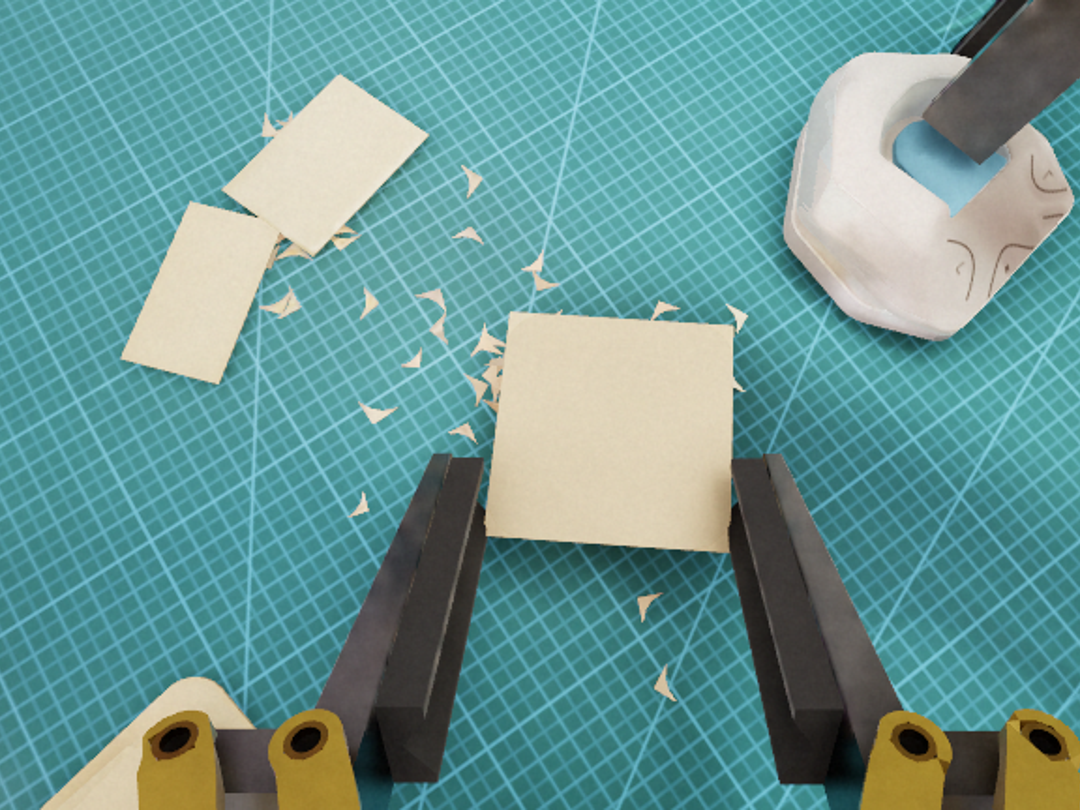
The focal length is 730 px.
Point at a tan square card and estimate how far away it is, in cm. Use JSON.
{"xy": [599, 473], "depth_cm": 17.8}
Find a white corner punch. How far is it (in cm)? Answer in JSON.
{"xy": [897, 252], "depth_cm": 20.0}
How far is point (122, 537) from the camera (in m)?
0.208
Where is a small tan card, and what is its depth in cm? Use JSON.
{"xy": [334, 143], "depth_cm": 23.7}
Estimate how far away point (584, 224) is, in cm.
23.3
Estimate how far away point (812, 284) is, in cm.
22.8
